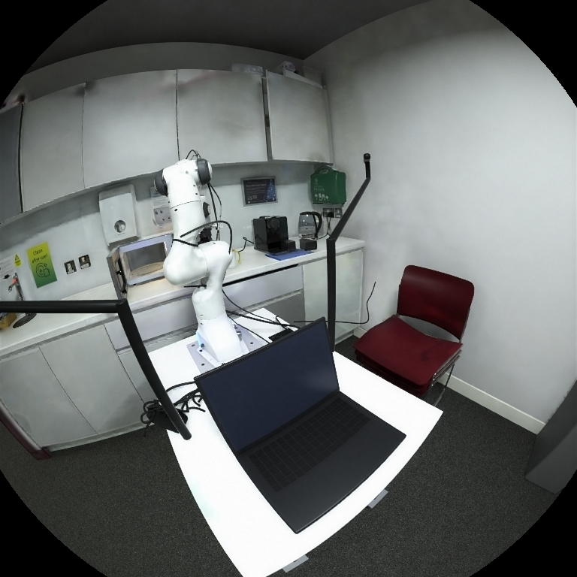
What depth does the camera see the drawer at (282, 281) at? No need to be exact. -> 145 centimeters
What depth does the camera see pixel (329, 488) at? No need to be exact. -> 34 centimeters
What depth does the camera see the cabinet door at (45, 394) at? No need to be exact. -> 72 centimeters
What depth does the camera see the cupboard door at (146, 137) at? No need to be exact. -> 98 centimeters
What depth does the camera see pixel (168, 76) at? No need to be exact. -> 88 centimeters
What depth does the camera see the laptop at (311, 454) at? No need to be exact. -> 42 centimeters
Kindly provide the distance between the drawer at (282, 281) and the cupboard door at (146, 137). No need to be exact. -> 123 centimeters
